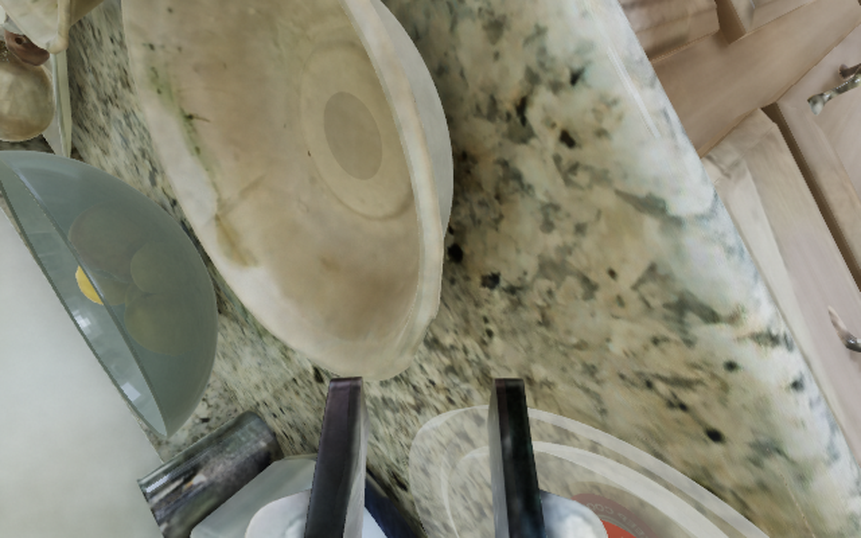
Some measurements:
The fruit bowl @ column 151, row 268: how far in front of the fingers, along the direction the hand points?
=> 0.213 metres
Should the jaws be shifted right to match up with the beige bowl @ column 302, row 140? (Y/N)
=> N
L/R offset to the fruit bowl @ column 151, row 268 from the tips?
=> 0.214 metres to the left
I'm aiming for point column 300, row 305: left or right from here?
=> left
How far are the gripper fingertips from point column 401, row 0?
=> 0.152 metres
If I wanted my jaws lined up with point column 213, row 190, how far would I slide sideways?
=> 0.123 metres to the left
